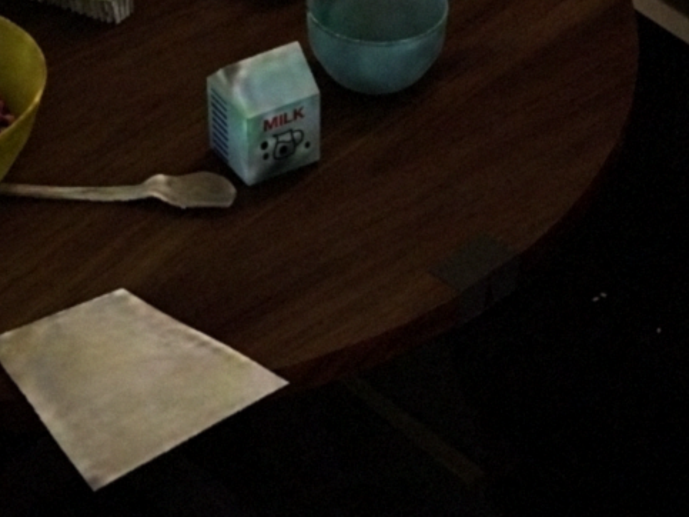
> Has the small wooden spoon @ x=193, y=196 got more than 0.63 meters of space between it and the camera? Yes or no?
Yes.
> Has the white napkin @ x=111, y=424 got more than 2.8 meters of space between it and the camera? Yes or no?
No.
> Has the point at x=29, y=462 got more than 0.7 meters of space between it and the camera? Yes or no?
Yes.
> Has the milk carton @ x=277, y=130 got more than 0.7 meters of space between it and the camera? Yes or no?
Yes.
> Has the point at x=44, y=382 got more than 0.61 meters of space between it and the camera? Yes or no?
Yes.
> Has the point at x=23, y=127 got more than 2 meters of space between it and the camera? Yes or no?
No.
> Say which is nearer to the lens: the point at x=549, y=376 or the point at x=184, y=280.
The point at x=184, y=280.
> I want to know how far the point at x=537, y=33 is from the camera. Answer in m.
1.42 meters.
